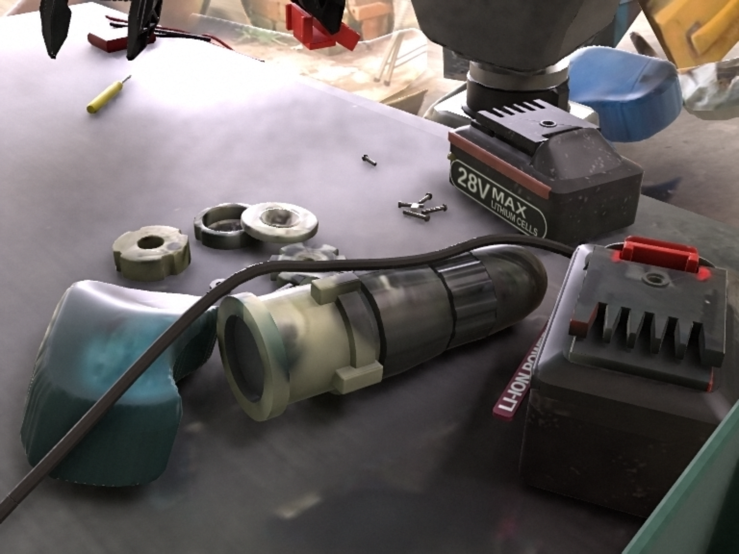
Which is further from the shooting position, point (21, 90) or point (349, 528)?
point (21, 90)

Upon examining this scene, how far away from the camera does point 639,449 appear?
271mm

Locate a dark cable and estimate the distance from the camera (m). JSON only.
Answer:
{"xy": [126, 376], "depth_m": 0.290}

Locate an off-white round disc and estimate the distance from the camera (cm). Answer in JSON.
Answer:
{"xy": [281, 225], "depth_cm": 45.7}

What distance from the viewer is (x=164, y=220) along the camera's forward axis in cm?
48.2

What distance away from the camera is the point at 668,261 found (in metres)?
0.310

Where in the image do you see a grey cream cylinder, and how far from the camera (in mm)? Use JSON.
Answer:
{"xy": [404, 332], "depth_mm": 326}

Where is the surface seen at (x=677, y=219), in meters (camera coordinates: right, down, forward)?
(0.188, -0.035, 0.488)

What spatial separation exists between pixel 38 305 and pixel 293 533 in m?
0.200

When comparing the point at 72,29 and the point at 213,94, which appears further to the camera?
the point at 72,29

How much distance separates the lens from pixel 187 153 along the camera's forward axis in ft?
1.867

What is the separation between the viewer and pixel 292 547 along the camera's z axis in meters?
0.277

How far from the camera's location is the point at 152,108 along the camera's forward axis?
0.647 meters

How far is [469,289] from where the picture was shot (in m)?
0.348

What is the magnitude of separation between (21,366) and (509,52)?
42.4 cm

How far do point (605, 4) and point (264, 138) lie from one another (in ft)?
0.933

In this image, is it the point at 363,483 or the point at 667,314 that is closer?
the point at 667,314

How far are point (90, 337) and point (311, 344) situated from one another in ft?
0.306

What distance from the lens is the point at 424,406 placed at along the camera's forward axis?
34.0 cm

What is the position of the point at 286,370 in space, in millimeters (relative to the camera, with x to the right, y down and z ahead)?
(-31, 35, 297)

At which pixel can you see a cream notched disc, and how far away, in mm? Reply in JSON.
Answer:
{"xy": [130, 255], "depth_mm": 419}
